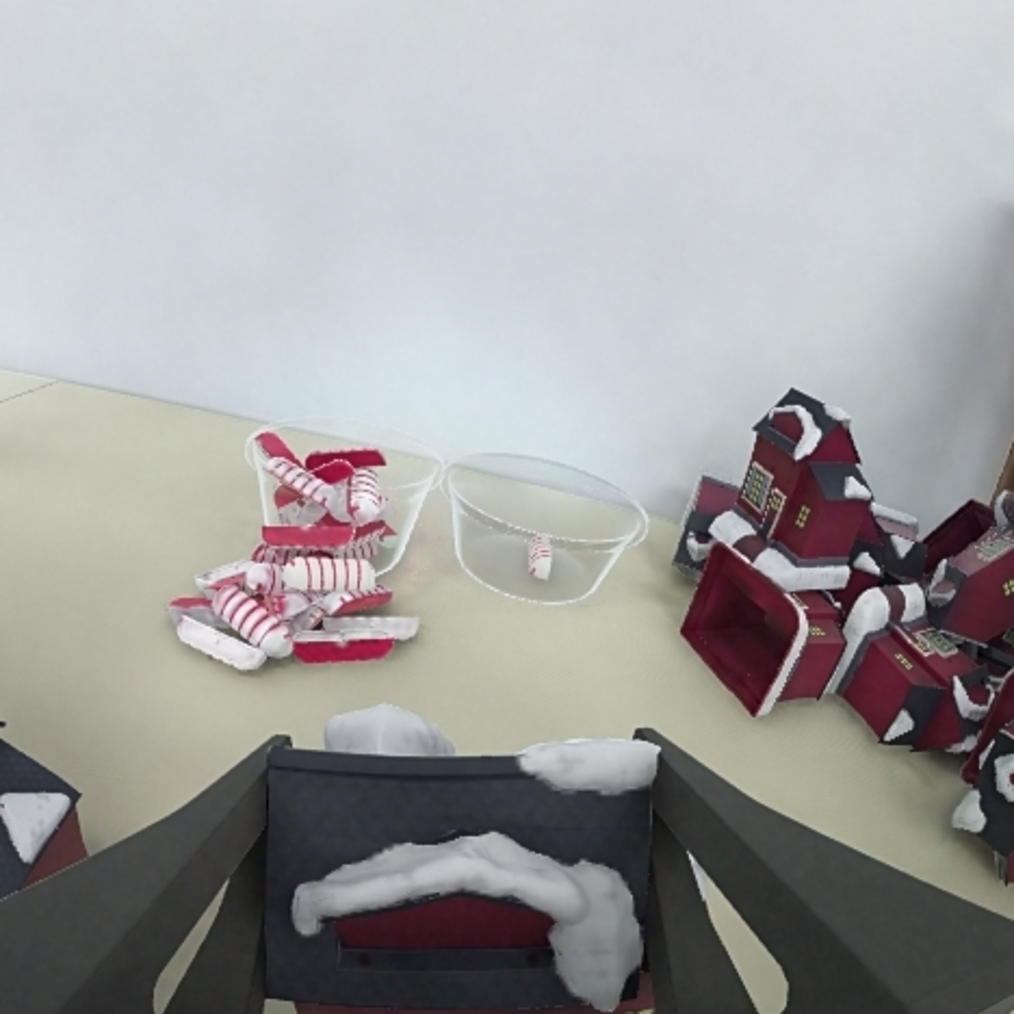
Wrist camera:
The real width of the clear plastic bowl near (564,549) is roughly 110mm.
